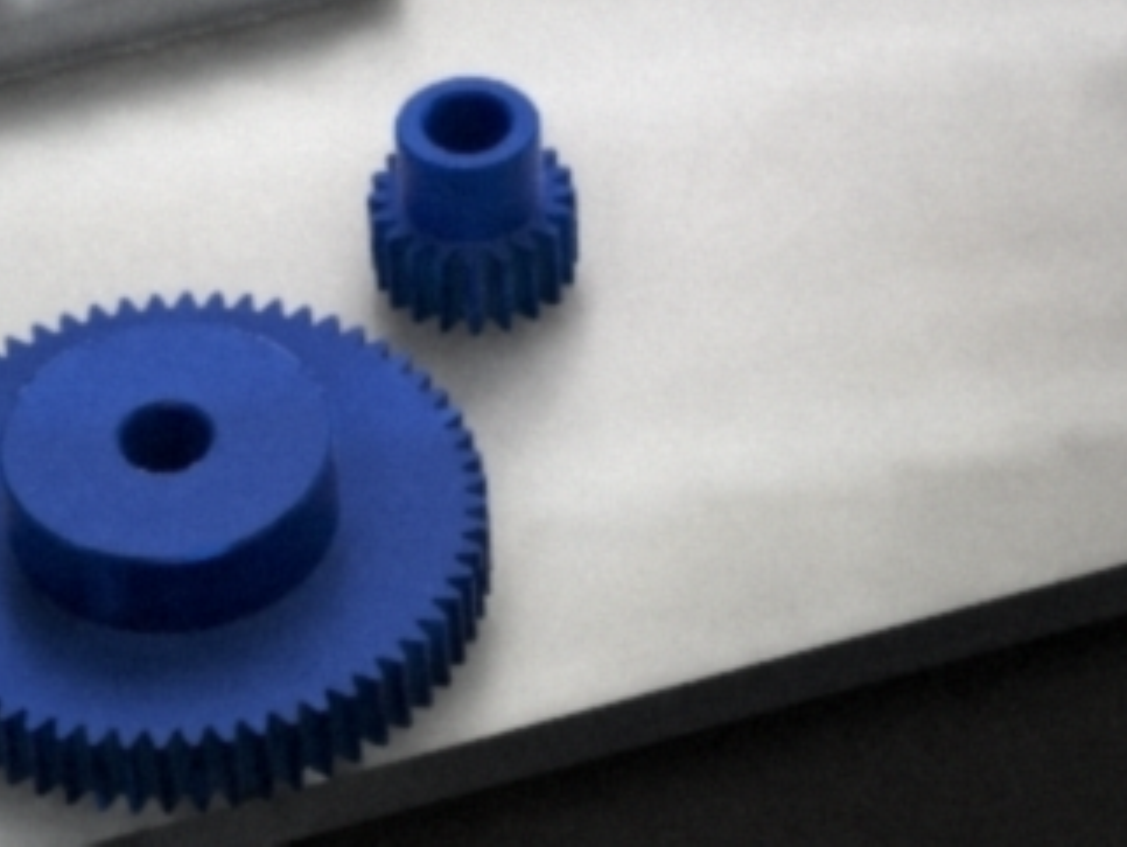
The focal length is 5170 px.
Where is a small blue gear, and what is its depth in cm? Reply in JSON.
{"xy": [439, 204], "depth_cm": 54.1}
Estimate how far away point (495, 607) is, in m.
0.518
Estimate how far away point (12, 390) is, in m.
0.532
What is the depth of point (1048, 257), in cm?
55.1
